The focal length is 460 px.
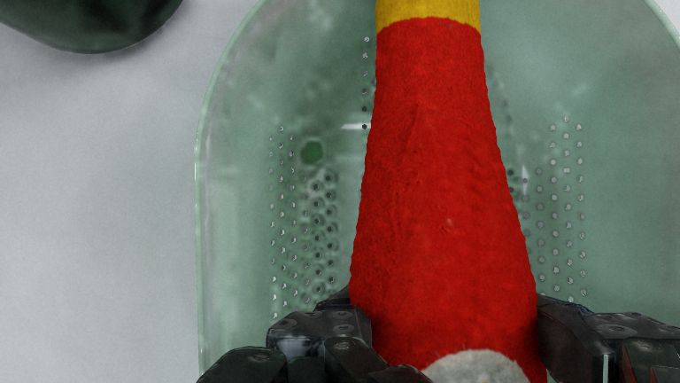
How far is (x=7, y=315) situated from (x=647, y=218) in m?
0.330

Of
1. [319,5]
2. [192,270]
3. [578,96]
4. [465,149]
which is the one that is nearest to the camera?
[465,149]

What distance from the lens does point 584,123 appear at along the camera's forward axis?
8.48 inches

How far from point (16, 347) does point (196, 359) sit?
10.5 cm

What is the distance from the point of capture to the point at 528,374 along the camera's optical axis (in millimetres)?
145

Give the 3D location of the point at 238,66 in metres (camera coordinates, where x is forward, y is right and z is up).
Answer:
(0.173, -0.038, 0.047)

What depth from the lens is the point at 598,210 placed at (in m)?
0.214

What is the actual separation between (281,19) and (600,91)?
5.49 inches

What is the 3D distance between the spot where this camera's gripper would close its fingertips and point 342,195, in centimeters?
8.0

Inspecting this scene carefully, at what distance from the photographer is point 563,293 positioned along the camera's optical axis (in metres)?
0.231

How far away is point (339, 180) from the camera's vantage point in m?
0.250

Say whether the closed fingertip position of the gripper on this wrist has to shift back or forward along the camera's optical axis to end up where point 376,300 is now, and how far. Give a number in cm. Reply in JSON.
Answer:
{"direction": "back", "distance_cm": 4.4}

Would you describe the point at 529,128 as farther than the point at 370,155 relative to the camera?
Yes

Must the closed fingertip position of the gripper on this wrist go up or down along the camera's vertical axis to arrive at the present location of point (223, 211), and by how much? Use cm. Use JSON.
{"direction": "up", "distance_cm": 3.4}

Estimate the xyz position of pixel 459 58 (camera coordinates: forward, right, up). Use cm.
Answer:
(16.2, 4.2, 4.7)

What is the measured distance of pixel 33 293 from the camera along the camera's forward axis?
26.4cm

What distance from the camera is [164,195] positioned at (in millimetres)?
261

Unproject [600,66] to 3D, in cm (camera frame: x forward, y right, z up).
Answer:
(19.2, 10.9, 5.2)

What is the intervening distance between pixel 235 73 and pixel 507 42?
0.431 ft

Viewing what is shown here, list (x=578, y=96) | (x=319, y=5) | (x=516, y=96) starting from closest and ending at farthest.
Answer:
(x=319, y=5)
(x=578, y=96)
(x=516, y=96)

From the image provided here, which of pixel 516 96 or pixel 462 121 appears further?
pixel 516 96

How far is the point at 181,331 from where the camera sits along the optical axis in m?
0.260

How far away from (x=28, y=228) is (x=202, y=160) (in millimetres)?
167

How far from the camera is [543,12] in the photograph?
19.5 cm

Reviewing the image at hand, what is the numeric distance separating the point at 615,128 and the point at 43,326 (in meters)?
0.314

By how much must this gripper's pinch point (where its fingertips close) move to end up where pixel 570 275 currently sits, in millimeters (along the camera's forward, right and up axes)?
(37, 76, 1)

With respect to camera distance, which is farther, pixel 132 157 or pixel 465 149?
pixel 132 157
